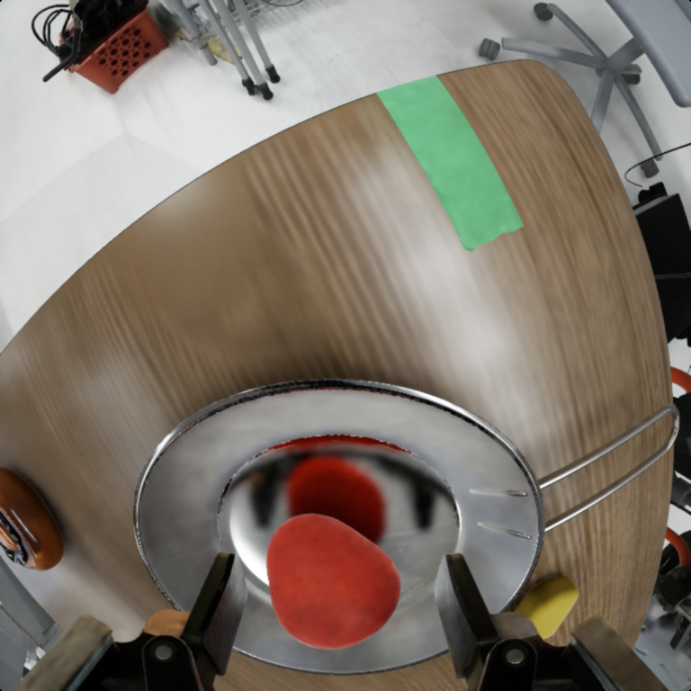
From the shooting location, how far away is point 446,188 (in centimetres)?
9.2

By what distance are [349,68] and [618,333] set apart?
970 mm

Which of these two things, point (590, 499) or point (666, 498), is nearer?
point (590, 499)

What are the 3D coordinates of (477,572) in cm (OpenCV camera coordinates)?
(5.0, 8.6, 10.1)

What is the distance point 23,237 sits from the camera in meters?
0.761

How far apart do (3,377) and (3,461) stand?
5.6 centimetres

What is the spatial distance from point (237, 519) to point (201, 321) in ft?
0.236

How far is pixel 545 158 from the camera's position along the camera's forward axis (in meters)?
0.089

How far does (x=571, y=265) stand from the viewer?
0.310 feet

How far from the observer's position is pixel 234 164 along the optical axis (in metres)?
0.091

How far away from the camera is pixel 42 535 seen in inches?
3.77

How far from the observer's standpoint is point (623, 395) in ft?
0.333

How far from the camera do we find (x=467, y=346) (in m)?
0.099

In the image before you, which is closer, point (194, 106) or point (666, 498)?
point (666, 498)

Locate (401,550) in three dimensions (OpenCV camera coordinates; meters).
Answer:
(0.021, 0.077, 0.109)

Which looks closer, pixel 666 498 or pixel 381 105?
pixel 381 105

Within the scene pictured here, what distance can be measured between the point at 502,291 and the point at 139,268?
0.118 metres

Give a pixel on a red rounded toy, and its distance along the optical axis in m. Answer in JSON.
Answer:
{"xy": [329, 578], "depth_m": 0.072}
